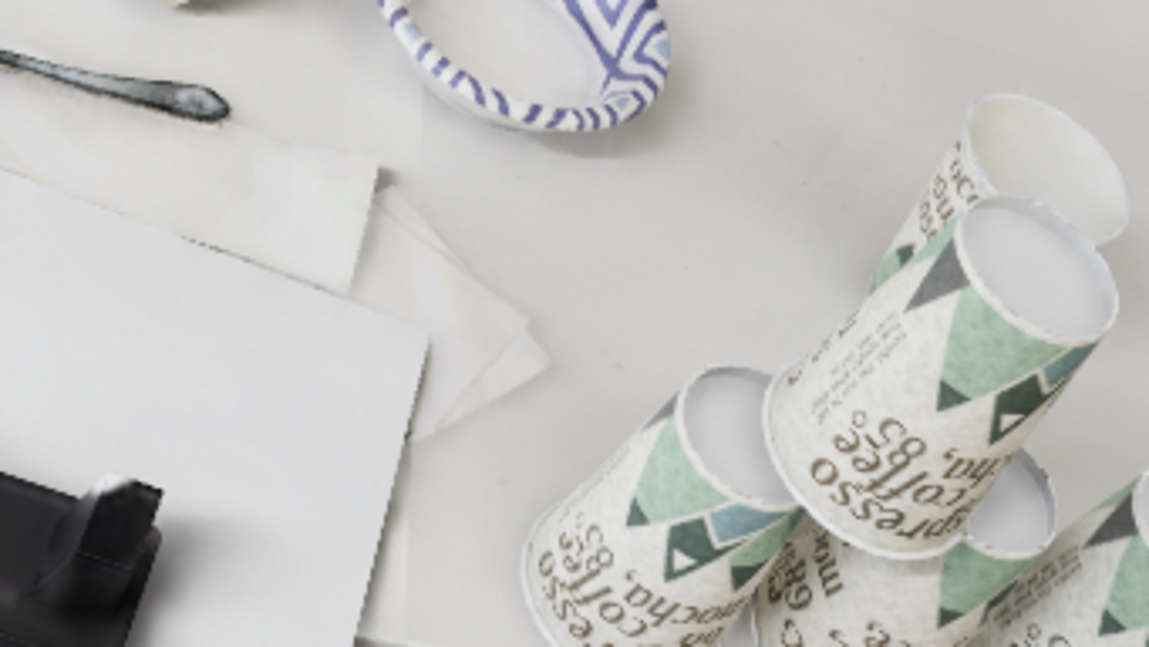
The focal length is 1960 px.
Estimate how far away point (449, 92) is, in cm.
89.6
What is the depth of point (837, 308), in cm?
93.6
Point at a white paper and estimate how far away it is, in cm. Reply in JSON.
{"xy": [308, 227], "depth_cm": 81.0}
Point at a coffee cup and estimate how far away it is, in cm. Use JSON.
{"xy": [601, 581], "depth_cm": 71.8}
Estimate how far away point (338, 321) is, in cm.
78.5
